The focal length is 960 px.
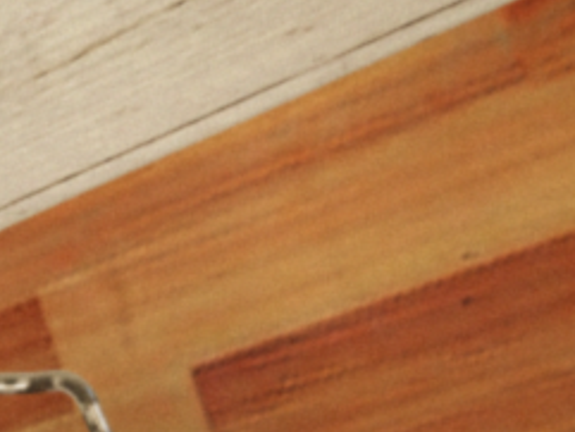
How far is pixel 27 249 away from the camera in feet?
0.73

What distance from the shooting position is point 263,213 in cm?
21.2

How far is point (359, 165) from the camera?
0.685 ft

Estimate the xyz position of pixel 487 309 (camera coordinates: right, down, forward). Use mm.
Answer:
(40, 19, 200)

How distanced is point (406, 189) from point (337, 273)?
22mm

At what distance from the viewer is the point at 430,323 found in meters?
0.20

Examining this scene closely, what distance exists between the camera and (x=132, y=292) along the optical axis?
0.711 feet

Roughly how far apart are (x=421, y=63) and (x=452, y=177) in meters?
0.03

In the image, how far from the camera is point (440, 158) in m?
0.20

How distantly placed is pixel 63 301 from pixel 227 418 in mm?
48

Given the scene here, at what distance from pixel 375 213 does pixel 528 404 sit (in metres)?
0.05

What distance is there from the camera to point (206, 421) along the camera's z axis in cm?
20.9

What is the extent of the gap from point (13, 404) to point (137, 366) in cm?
3.3

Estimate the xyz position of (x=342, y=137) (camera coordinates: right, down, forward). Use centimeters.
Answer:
(1.1, -1.6, 21.0)

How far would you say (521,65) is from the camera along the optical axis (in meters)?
0.20

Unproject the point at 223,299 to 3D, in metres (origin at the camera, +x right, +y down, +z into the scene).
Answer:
(-0.014, 0.019, 0.212)

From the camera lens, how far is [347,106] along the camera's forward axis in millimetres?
211

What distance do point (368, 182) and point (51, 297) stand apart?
0.256ft
